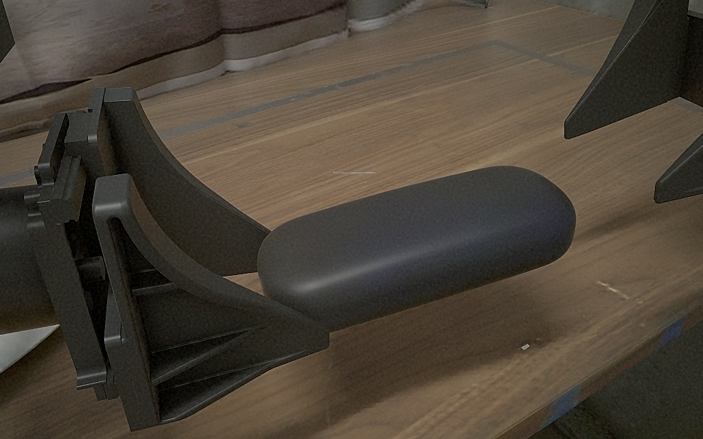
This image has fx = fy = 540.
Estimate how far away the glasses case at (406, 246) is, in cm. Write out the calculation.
Physical size ~ 15.5 cm
Endpoints: (262, 290), (569, 198)
Apparent size = sqrt((569 - 262)**2 + (290 - 198)**2) = 320 px
Distance = focal length * physical size / apparent size = 540 * 15.5 / 320 = 26.2 cm
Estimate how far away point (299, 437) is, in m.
0.282
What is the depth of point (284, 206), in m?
0.465
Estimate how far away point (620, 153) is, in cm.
51.0
